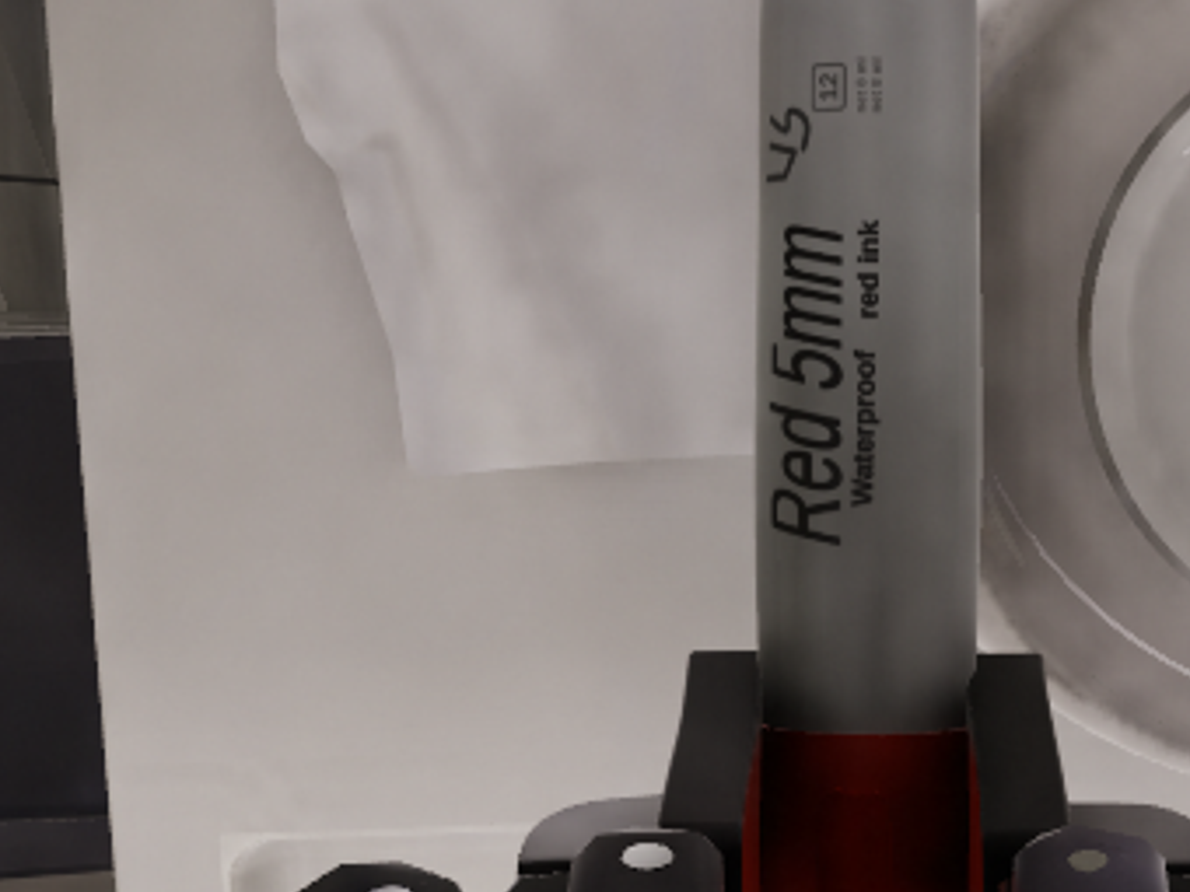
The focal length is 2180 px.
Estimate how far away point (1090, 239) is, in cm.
22.8
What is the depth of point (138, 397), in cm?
31.9
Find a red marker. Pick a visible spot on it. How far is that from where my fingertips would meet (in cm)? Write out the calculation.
Where the fingertips would meet: at (867, 746), depth ≈ 21.3 cm
Red marker: at (901, 264), depth ≈ 19.6 cm
Ahead = object depth − fingertip depth = 19.6 − 21.3 = -1.7 cm
Right of the fingertips ≈ 0.3 cm
Down from the fingertips ≈ -4.5 cm
Straight-line distance = √(ahead² + right² + down²) = √((-1.7)² + 0.3² + (-4.5)²) = 4.8 cm
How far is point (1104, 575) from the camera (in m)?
0.233
